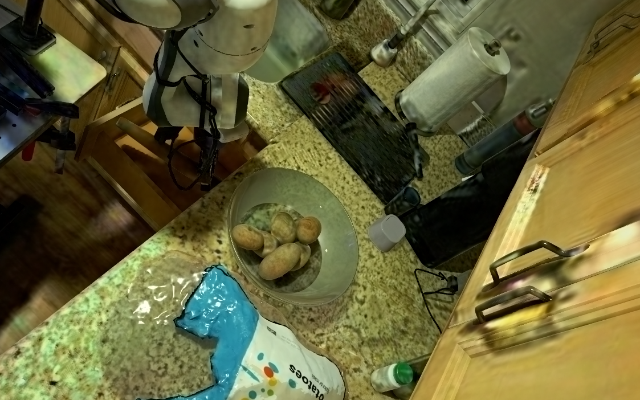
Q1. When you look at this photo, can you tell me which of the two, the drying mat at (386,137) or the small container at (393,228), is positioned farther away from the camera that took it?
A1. The drying mat

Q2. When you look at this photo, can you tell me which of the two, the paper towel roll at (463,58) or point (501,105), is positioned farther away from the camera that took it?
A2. Point (501,105)

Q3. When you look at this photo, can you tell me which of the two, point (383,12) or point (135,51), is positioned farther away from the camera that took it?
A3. Point (383,12)

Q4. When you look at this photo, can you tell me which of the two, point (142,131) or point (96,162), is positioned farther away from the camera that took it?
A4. Point (96,162)

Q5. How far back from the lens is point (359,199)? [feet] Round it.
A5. Approx. 4 feet

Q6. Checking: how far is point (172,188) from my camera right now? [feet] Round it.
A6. Approx. 4 feet

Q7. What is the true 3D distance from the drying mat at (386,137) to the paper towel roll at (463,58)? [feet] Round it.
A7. Approx. 1 foot

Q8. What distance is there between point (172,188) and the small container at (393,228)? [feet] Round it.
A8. Approx. 2 feet

